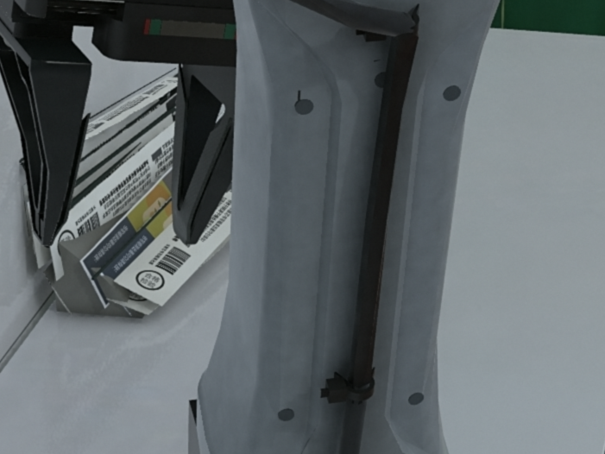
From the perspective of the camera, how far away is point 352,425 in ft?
1.657

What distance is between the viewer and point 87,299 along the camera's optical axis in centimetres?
96.0

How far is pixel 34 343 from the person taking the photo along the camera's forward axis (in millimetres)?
940

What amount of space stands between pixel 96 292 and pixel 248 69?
0.502 m

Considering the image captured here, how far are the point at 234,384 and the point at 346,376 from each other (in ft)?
0.125

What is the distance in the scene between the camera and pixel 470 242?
1028 millimetres

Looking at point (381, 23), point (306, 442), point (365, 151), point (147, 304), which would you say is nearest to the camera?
point (381, 23)

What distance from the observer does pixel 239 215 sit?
505mm

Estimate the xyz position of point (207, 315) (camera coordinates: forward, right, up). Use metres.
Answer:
(0.962, -0.045, -0.042)

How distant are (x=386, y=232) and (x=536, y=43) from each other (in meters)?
0.833

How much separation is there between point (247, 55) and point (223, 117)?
0.770 feet

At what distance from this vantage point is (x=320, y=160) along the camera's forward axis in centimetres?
45.9

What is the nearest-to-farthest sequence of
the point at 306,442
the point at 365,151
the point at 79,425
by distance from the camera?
the point at 365,151, the point at 306,442, the point at 79,425

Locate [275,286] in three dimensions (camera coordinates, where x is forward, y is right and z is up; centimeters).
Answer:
(48.4, -0.6, -1.4)

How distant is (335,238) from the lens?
1.551ft

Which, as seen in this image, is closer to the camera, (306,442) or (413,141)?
(413,141)

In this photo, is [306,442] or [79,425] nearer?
[306,442]

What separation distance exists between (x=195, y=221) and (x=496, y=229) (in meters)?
0.351

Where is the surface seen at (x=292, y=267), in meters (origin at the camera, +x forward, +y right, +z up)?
(0.479, -0.002, -0.009)

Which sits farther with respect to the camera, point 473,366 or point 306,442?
point 473,366

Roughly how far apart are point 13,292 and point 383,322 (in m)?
0.472

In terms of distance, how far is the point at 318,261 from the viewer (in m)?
0.479

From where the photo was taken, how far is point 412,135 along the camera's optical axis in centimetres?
45.7
